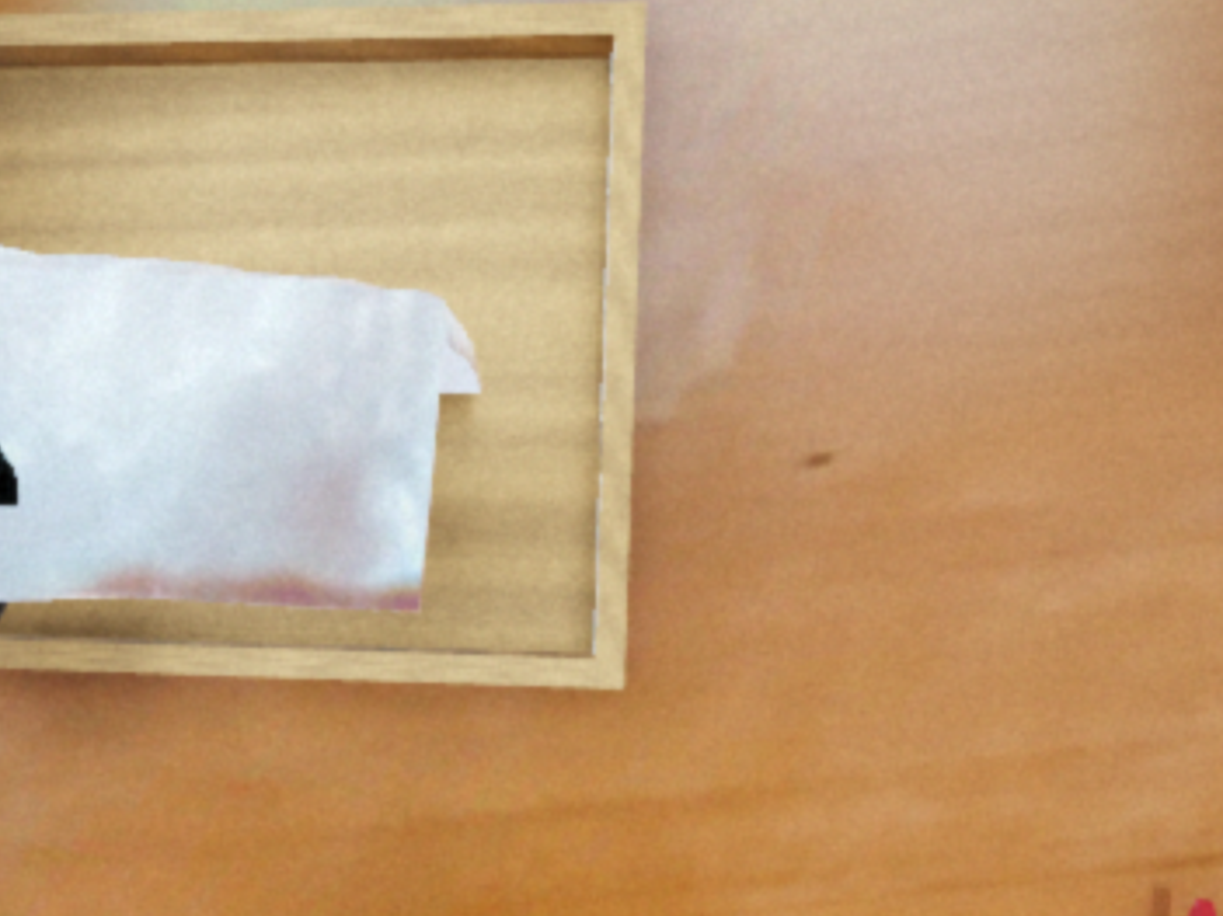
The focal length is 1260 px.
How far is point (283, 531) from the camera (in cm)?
18.8
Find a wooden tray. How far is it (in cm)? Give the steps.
Position in the image: (621, 210)
Endpoints: (607, 688), (630, 3)
Size in the image = √((630 − 607)² + (688 − 3)²) = 685 px
Real size ≈ 18.0 cm
Depth = focal length × real size ÷ size in the image = 1260 × 18.0 ÷ 685 = 33.1 cm
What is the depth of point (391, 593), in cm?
18.9
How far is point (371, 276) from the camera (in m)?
0.357
